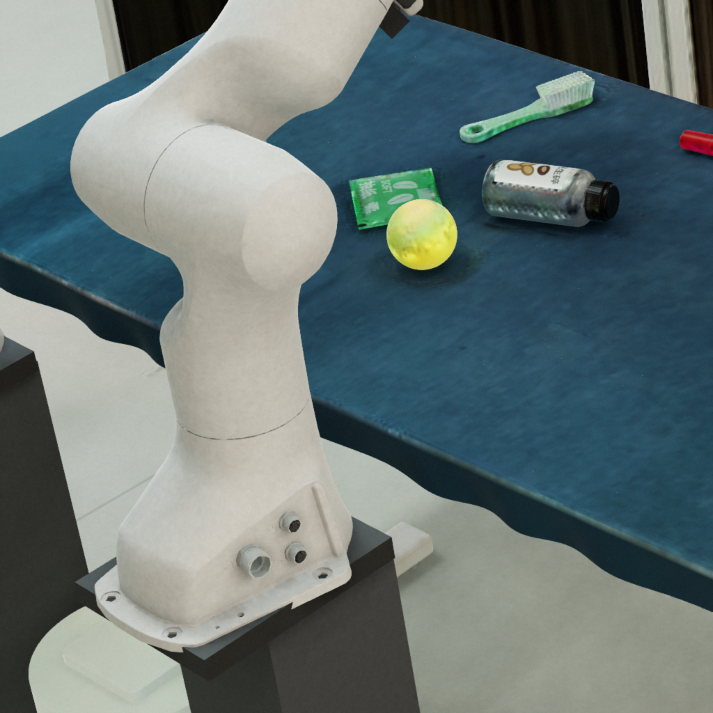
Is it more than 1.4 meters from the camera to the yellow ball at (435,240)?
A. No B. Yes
B.
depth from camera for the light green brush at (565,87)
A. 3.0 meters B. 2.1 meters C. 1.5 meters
A.
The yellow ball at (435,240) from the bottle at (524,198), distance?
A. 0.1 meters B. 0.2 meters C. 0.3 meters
A.
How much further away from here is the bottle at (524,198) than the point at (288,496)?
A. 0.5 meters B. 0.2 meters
A.
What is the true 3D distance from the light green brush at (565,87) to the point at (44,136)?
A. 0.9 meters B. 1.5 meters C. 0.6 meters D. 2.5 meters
C.
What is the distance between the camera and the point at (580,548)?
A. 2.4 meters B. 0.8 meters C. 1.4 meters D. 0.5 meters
A.
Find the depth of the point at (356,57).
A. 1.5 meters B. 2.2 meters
B.
